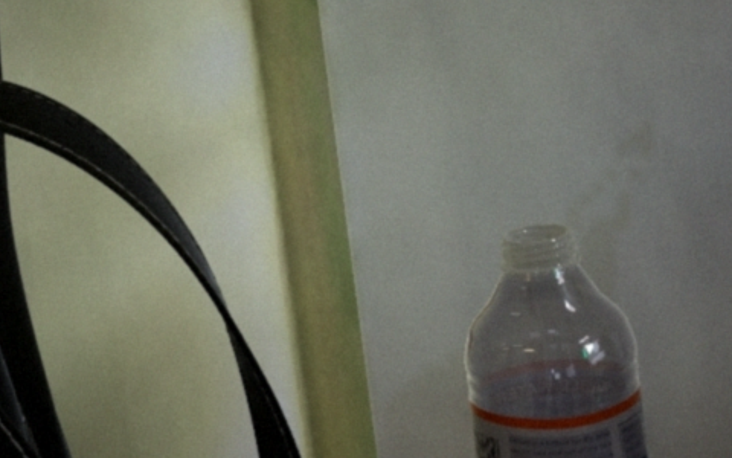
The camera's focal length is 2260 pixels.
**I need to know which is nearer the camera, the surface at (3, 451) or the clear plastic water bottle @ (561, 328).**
The surface at (3, 451).

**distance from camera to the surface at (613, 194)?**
About 1.32 metres.

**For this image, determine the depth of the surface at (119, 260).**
About 1.28 metres.

